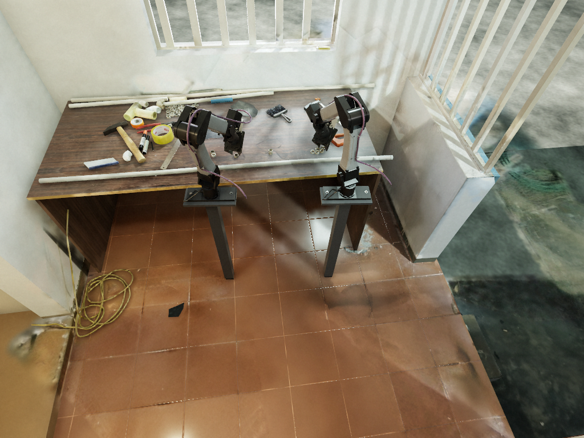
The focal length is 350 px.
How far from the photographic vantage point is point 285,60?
1922mm

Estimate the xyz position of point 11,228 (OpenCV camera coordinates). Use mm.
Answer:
(-1197, 43, 1483)

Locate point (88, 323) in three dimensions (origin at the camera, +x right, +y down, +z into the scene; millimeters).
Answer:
(-1127, 580, 1925)

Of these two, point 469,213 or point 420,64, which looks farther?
point 420,64

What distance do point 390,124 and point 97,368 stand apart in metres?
2.273

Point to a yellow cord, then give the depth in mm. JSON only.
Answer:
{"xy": [101, 290], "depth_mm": 2026}

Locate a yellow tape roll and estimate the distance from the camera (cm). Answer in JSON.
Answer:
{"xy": [166, 137], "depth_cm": 172.2}

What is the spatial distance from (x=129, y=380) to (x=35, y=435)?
1.358 feet

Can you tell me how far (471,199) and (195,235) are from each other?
1.648 m

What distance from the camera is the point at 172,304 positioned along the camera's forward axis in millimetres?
2006

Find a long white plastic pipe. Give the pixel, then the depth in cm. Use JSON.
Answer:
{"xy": [129, 174], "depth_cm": 158.9}

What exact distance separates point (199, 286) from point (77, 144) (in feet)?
3.267

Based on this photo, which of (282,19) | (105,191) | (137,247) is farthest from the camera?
(137,247)

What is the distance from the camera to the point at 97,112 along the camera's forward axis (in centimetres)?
188.8

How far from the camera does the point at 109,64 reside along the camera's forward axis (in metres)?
1.816

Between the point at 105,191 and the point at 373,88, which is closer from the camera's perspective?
the point at 105,191

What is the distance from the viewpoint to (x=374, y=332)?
1.939 meters

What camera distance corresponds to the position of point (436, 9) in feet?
5.932

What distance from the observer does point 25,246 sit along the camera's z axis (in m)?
1.560

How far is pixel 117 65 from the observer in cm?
182.3
